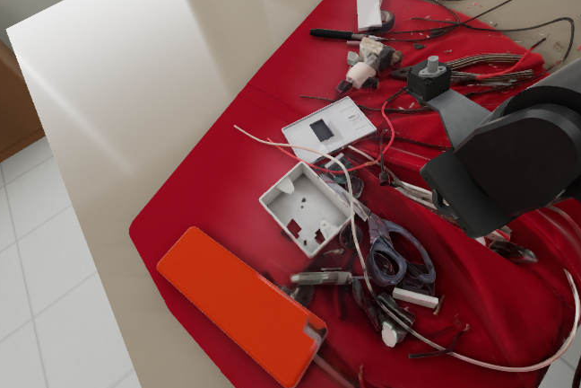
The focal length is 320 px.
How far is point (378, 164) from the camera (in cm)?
45.6
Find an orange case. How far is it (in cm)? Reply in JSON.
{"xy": [259, 307], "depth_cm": 37.1}
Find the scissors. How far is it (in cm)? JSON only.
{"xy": [385, 242], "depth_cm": 39.4}
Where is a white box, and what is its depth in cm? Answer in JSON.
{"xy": [294, 192], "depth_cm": 44.8}
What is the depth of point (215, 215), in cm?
48.7
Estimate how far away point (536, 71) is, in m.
0.526
